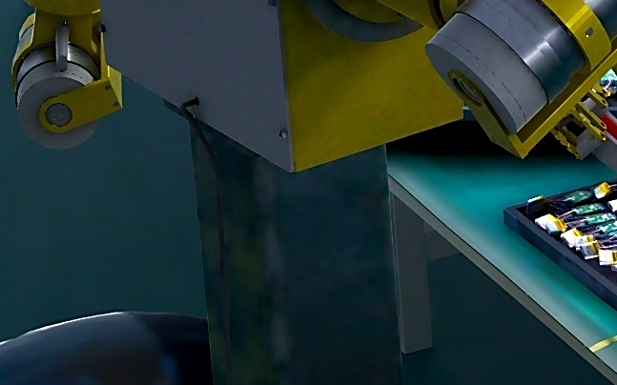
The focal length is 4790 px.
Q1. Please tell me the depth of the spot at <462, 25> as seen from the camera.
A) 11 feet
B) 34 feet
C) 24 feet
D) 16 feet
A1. A

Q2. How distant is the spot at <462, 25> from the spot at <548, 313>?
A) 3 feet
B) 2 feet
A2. A

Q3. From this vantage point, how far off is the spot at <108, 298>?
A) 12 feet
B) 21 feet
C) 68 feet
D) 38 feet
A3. B

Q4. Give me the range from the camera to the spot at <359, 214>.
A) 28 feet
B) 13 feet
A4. B

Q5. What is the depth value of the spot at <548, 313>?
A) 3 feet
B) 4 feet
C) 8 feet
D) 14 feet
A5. D

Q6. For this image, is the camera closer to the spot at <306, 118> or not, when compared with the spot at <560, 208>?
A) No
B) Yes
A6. B

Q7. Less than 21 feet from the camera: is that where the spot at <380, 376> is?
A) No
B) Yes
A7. B

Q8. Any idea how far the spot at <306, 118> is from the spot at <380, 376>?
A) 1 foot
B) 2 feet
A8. A

